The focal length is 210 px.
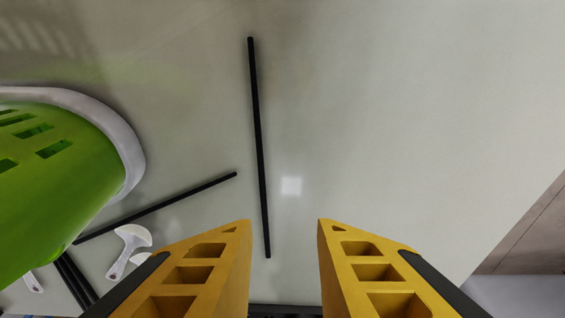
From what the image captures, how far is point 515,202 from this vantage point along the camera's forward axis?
0.217 metres

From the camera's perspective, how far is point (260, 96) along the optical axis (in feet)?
0.550

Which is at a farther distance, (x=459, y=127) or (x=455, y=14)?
(x=459, y=127)

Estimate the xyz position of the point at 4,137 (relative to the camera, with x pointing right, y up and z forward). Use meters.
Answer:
(-0.152, 0.012, 0.116)

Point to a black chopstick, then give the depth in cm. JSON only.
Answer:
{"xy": [133, 216], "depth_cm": 23.3}

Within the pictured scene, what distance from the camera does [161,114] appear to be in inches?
7.00

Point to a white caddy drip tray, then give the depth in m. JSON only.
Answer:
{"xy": [112, 125], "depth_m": 0.167}

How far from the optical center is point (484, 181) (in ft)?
0.670

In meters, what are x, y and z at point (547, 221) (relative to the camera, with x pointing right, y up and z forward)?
(1.504, -0.355, 1.206)

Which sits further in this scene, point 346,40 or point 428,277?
point 346,40

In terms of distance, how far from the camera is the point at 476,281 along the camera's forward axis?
4.257ft

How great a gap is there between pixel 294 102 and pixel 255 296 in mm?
304

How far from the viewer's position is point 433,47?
14.7 centimetres

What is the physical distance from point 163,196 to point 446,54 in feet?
0.908

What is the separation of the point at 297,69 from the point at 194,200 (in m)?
0.168

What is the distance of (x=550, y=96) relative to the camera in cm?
16.2

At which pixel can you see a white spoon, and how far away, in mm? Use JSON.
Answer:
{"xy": [132, 236], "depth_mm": 252}

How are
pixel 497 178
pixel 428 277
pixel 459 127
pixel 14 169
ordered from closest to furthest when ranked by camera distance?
1. pixel 428 277
2. pixel 14 169
3. pixel 459 127
4. pixel 497 178

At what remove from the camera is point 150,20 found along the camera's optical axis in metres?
0.143
